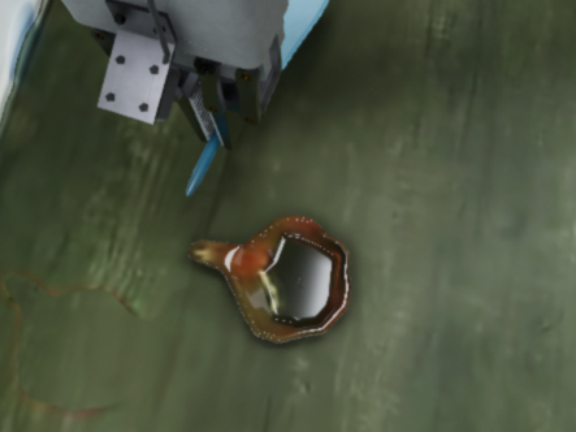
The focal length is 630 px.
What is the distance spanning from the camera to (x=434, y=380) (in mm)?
385

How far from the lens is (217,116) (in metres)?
0.34

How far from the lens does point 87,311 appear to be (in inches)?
16.21

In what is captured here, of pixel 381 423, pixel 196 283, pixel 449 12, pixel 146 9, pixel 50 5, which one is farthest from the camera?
pixel 50 5

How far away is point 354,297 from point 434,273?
0.171 feet

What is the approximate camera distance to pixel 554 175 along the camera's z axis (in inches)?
16.33

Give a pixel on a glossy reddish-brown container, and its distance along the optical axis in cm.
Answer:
(290, 254), 39.9 cm

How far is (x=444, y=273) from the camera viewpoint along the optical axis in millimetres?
402

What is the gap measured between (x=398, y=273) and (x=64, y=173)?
243 millimetres

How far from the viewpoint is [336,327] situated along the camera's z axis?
39.8cm

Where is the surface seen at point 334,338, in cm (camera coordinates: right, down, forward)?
(2.8, 7.6, 39.6)

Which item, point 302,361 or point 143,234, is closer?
point 302,361

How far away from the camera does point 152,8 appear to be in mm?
218

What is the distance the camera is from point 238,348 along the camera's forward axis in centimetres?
39.8

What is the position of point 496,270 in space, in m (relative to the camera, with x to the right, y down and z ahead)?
(0.127, 0.033, 0.400)

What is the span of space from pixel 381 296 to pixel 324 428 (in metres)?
0.09

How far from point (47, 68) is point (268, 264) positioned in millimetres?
237

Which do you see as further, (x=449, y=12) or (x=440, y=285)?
(x=449, y=12)
